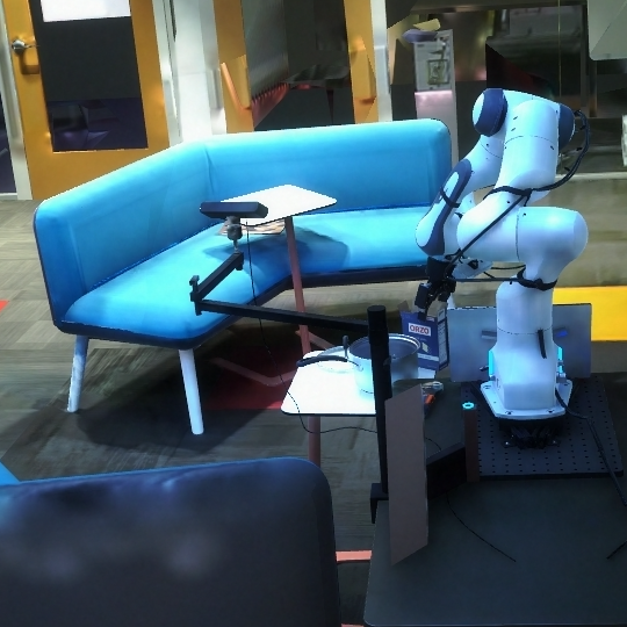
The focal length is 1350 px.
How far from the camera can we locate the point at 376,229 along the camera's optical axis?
17.060 feet

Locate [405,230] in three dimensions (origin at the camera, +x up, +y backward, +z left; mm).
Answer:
(318, -5163, -353)

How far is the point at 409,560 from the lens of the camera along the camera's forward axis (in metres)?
2.295

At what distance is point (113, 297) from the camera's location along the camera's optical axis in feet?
15.417

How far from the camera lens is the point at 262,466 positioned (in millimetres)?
2609

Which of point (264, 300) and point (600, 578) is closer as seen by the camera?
point (600, 578)

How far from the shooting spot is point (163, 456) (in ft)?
14.796

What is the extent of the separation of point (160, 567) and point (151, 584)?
0.045 m

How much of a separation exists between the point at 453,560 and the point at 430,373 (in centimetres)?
114.5

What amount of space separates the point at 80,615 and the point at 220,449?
6.103 ft

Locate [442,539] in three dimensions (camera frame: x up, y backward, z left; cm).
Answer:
(-39.5, -235.1, -22.6)

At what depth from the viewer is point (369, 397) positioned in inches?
129.17

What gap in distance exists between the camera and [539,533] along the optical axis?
2.342m

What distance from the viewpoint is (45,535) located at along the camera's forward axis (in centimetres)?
259.7

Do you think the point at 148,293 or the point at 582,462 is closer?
the point at 582,462

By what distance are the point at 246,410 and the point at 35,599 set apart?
2192 mm
